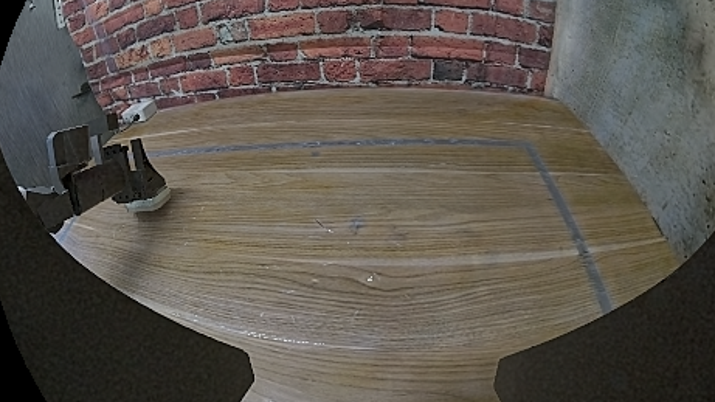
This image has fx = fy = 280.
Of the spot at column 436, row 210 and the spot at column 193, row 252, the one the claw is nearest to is the spot at column 436, row 210.
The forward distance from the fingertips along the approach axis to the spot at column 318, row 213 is 331 millimeters.
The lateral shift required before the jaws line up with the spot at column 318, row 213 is 99 millimeters to the left.
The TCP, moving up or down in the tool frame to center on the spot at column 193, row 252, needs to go 52 millimeters down.
